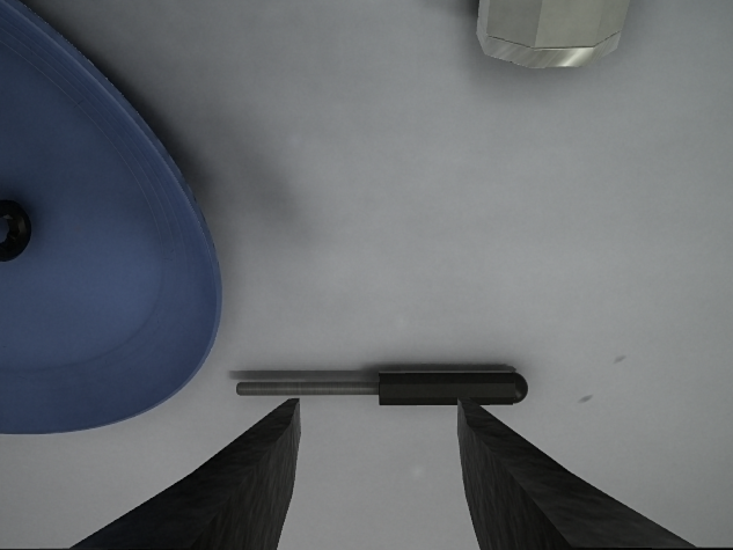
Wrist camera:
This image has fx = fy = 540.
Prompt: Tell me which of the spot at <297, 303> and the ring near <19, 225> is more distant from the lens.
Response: The spot at <297, 303>.

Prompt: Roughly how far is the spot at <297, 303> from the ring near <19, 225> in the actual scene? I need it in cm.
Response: 9.0 centimeters.

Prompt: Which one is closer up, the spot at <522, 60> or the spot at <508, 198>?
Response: The spot at <522, 60>.

